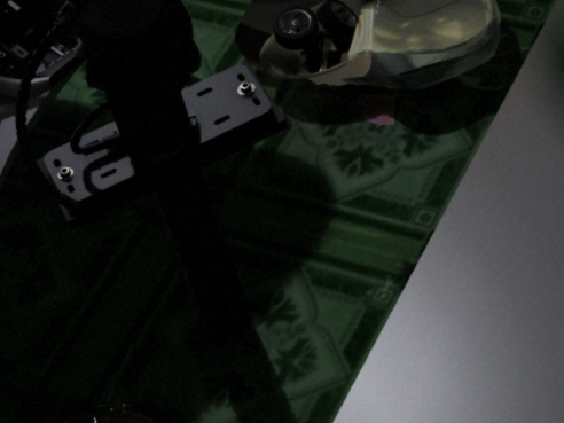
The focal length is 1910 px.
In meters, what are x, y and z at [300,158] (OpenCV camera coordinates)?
(0.020, -0.056, 2.019)

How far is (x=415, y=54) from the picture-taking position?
2083mm

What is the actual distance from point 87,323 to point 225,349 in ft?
0.497

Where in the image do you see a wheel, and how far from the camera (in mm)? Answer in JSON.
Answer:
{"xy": [297, 39], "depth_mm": 2063}

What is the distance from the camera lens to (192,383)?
1.859 metres

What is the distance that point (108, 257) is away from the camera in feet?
6.506

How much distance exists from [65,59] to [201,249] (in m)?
0.217

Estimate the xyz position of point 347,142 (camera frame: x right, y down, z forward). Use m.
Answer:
(0.070, -0.073, 2.021)

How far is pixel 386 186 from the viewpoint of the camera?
1972mm

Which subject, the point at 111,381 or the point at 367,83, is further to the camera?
the point at 367,83

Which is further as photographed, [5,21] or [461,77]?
[461,77]

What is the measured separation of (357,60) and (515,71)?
170 mm

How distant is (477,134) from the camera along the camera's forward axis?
1.993 metres

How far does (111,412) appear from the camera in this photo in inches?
72.48

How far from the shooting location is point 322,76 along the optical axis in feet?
6.693

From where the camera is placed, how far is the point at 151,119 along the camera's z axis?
64.23 inches

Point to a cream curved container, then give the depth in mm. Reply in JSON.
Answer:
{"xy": [449, 29], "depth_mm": 2057}

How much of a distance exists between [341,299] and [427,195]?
15.2 cm
